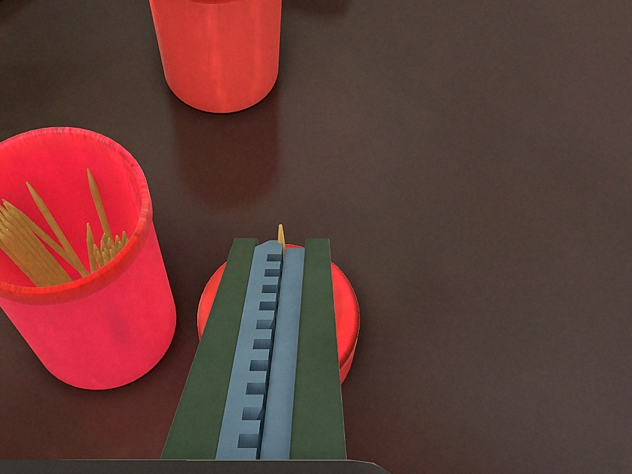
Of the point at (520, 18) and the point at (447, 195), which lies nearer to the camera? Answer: the point at (447, 195)
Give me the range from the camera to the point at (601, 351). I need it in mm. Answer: 265 mm
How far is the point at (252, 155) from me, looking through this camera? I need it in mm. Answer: 296 mm
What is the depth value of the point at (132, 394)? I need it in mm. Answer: 249 mm
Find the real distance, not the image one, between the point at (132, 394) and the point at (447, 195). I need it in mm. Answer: 134 mm
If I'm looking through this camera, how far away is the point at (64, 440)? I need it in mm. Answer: 241 mm
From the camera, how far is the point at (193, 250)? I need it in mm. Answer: 275 mm
